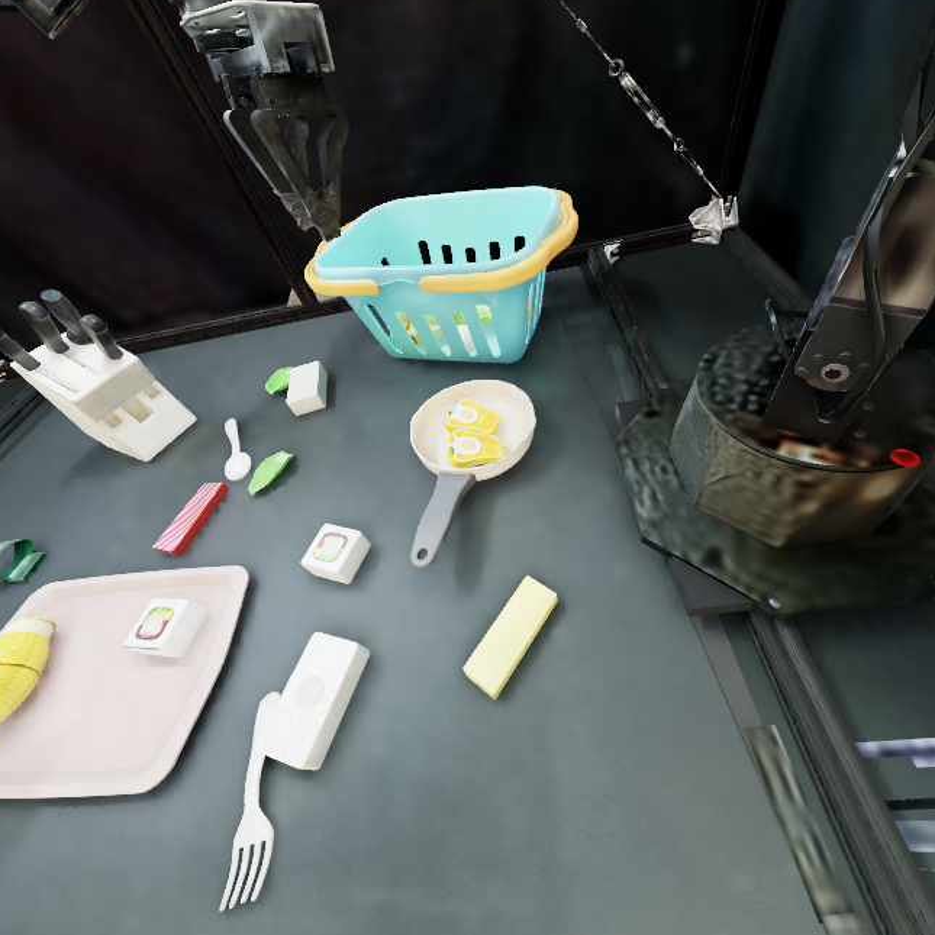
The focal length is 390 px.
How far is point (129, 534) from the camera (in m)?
0.40
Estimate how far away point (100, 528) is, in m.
0.41
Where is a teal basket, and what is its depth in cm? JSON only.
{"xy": [371, 238], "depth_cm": 48.3}
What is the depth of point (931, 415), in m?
0.20
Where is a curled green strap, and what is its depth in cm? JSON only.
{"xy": [22, 557], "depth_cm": 39.7}
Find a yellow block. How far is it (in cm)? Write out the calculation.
Pixel: (513, 641)
Edges: (478, 685), (544, 585)
Size in the image = sqrt((544 - 478)^2 + (685 - 585)^2) = 120 px
Actual size ≈ 7.6 cm
Depth = focal length * actual size / size in the image = 390 * 7.6 / 120 = 24.7 cm
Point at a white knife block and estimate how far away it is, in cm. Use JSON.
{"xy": [134, 395], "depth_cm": 43.2}
